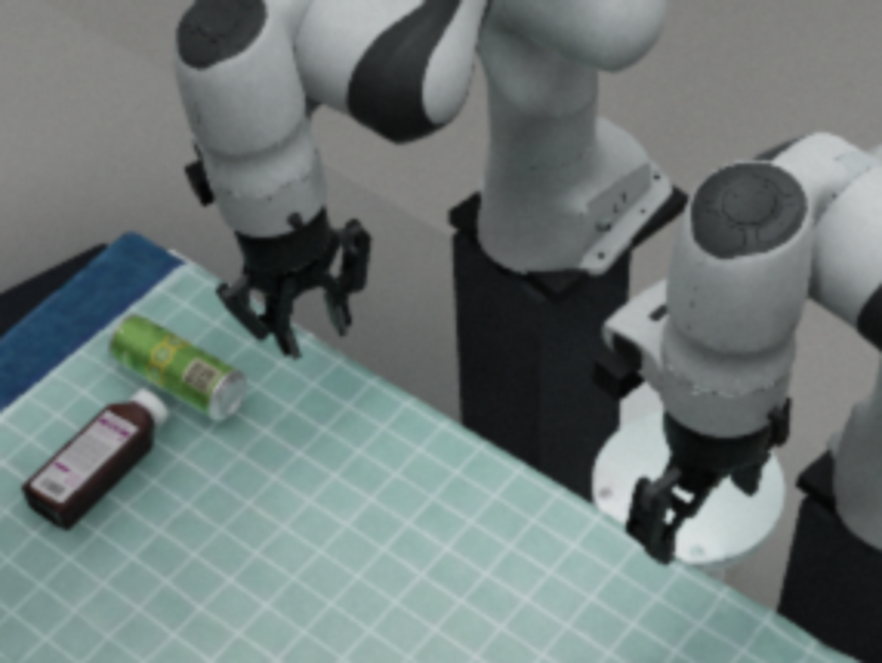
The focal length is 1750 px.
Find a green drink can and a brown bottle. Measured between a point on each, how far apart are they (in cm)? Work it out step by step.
Green drink can: at (146, 359), depth ≈ 178.4 cm
Brown bottle: at (115, 430), depth ≈ 174.2 cm
Gap in the image plane ≈ 7.8 cm
Depth gap = 178.4 - 174.2 = 4.2 cm
Total distance = sqrt(gap in the image plane^2 + depth gap^2) = sqrt(7.8^2 + 4.2^2) = 8.9 cm
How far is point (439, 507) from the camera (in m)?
1.71
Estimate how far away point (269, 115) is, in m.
1.26
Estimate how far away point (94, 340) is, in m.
1.87
